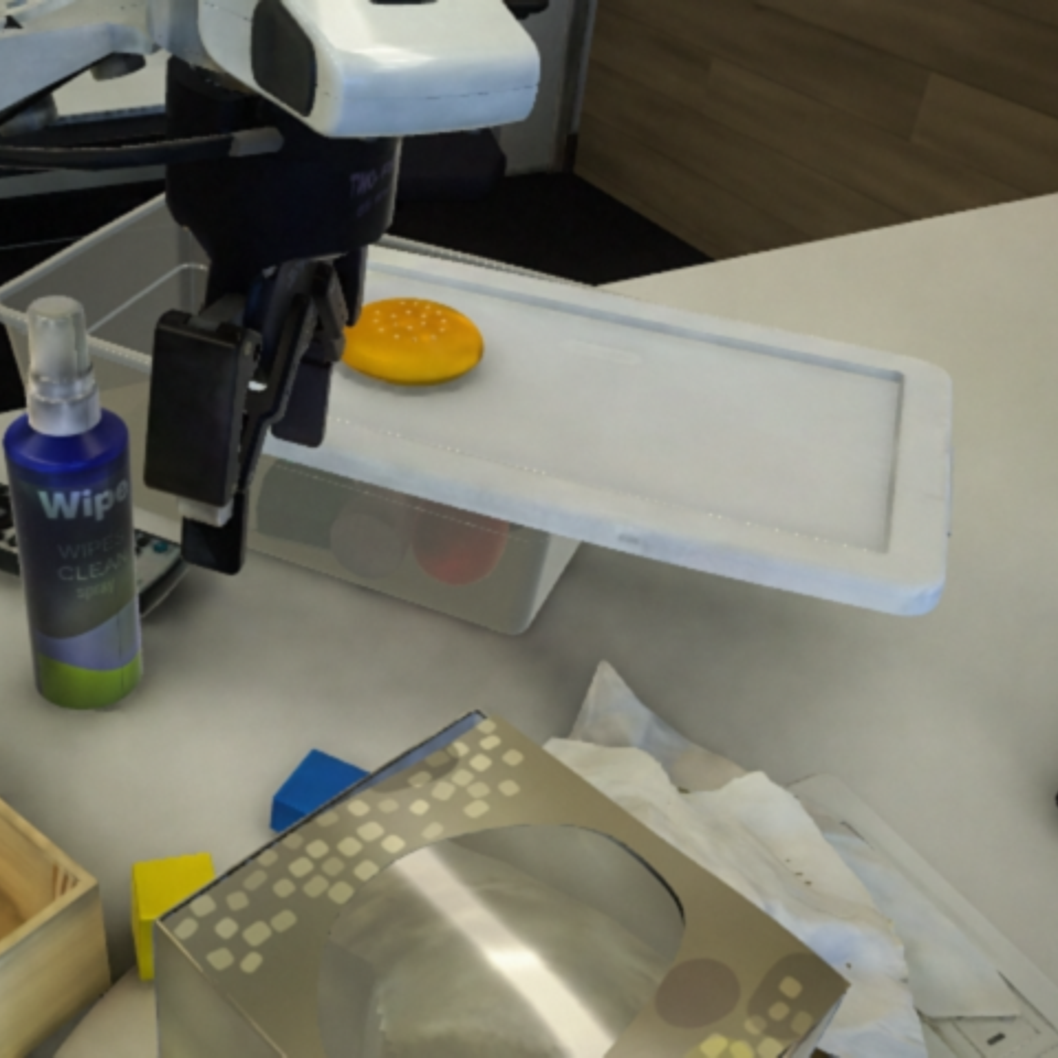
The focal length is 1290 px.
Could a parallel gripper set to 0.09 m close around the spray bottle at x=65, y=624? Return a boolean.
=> True
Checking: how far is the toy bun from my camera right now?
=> 0.609 m.
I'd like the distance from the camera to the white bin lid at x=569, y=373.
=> 0.636 m.
